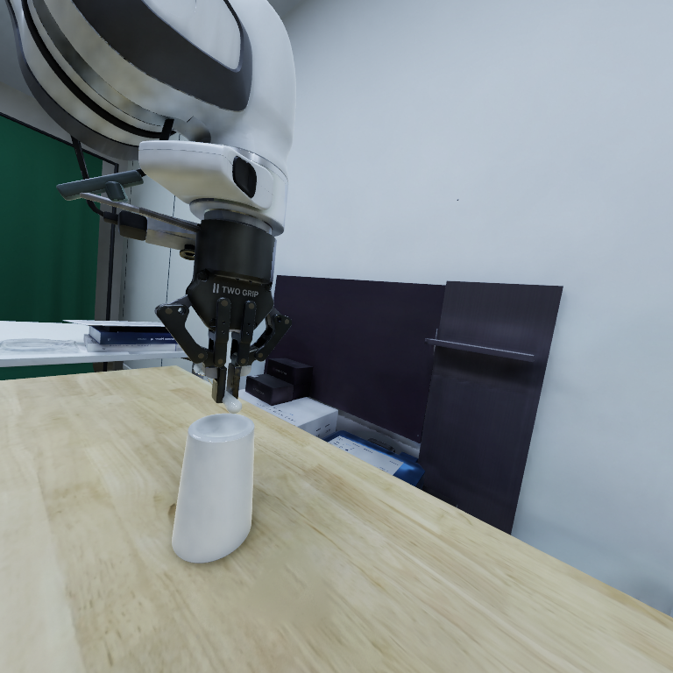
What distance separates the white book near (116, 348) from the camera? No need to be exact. 0.88 m.
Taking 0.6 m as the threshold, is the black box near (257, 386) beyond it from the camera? Yes.
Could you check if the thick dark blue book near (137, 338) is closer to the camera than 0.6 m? No.
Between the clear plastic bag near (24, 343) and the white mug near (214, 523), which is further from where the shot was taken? The clear plastic bag.
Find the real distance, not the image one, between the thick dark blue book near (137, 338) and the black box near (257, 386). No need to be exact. 0.47 m.
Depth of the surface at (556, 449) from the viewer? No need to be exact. 0.73 m.
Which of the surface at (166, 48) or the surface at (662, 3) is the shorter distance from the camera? The surface at (166, 48).
